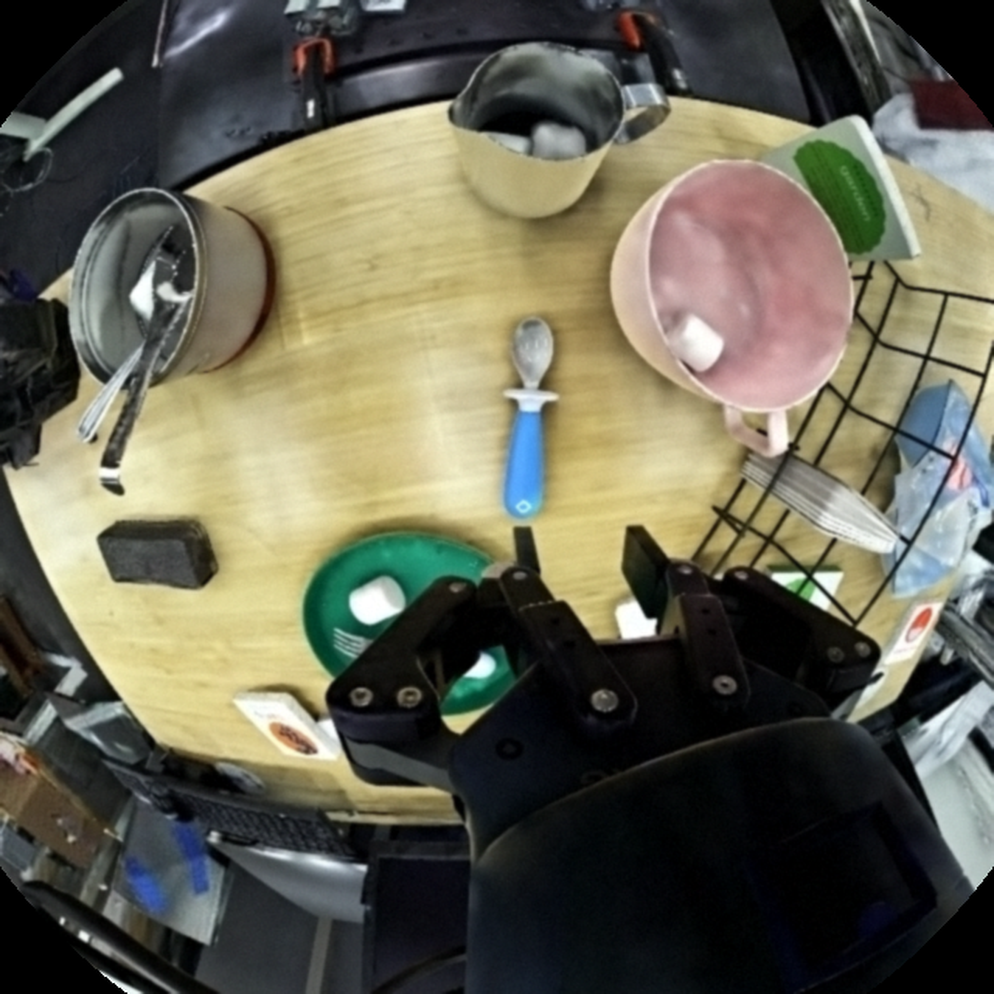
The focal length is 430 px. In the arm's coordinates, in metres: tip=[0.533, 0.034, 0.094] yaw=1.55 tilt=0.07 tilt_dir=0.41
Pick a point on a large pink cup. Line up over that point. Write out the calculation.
Large pink cup: pixel (699, 261)
Spot straight below the gripper: (544, 460)
Gap right in the image ≈ 0.096 m
Gap up in the image ≈ 0.137 m
Image right, in the arm's axes = (cos(yaw), sin(yaw)) = (cos(1.55), sin(1.55)) = (0.021, 1.000)
Image up, in the arm's axes = (-sin(yaw), cos(yaw)) = (-1.000, 0.021)
Move = gap right × image right + gap up × image up = 0.096 × (0.021, 1.000) + 0.137 × (-1.000, 0.021) = (-0.135, 0.099) m
Goal = tip + move = (0.533, 0.034) + (-0.135, 0.099) = (0.398, 0.133) m
Distance to move = √((-0.135)² + 0.099²) = 0.167 m
Lined up to begin with (within 0.02 m)? 0.167 ≥ 0.02, so no
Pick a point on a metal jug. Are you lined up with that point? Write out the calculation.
Metal jug: pixel (505, 184)
Spot straight below the gripper: (544, 460)
Gap right in the image ≈ -0.026 m
Gap up in the image ≈ 0.162 m
Image right, in the arm's axes = (cos(yaw), sin(yaw)) = (cos(1.55), sin(1.55)) = (0.021, 1.000)
Image up, in the arm's axes = (-sin(yaw), cos(yaw)) = (-1.000, 0.021)
Move = gap right × image right + gap up × image up = -0.026 × (0.021, 1.000) + 0.162 × (-1.000, 0.021) = (-0.163, -0.023) m
Goal = tip + move = (0.533, 0.034) + (-0.163, -0.023) = (0.370, 0.011) m
Distance to move = √((-0.163)² + (-0.023)²) = 0.165 m
Lined up (within 0.02 m)? 0.165 ≥ 0.02, so no
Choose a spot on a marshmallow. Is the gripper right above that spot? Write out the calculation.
Marshmallow: pixel (696, 345)
Spot straight below the gripper: (544, 460)
Gap right in the image ≈ 0.083 m
Gap up in the image ≈ 0.082 m
Image right, in the arm's axes = (cos(yaw), sin(yaw)) = (cos(1.55), sin(1.55)) = (0.021, 1.000)
Image up, in the arm's axes = (-sin(yaw), cos(yaw)) = (-1.000, 0.021)
Move = gap right × image right + gap up × image up = 0.083 × (0.021, 1.000) + 0.082 × (-1.000, 0.021) = (-0.080, 0.085) m
Goal = tip + move = (0.533, 0.034) + (-0.080, 0.085) = (0.453, 0.119) m
Distance to move = √((-0.080)² + 0.085²) = 0.117 m
Lined up (within 0.02 m)? 0.117 ≥ 0.02, so no
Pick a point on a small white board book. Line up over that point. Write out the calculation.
Small white board book: pixel (277, 713)
Spot straight below the gripper: (544, 460)
Gap right in the image ≈ -0.251 m
Gap up in the image ≈ -0.244 m
Image right, in the arm's axes = (cos(yaw), sin(yaw)) = (cos(1.55), sin(1.55)) = (0.021, 1.000)
Image up, in the arm's axes = (-sin(yaw), cos(yaw)) = (-1.000, 0.021)
Move = gap right × image right + gap up × image up = -0.251 × (0.021, 1.000) + (-0.244) × (-1.000, 0.021) = (0.239, -0.256) m
Goal = tip + move = (0.533, 0.034) + (0.239, -0.256) = (0.772, -0.222) m
Distance to move = √(0.239² + (-0.256)²) = 0.350 m
Lined up to begin with (within 0.02 m)? 0.350 ≥ 0.02, so no
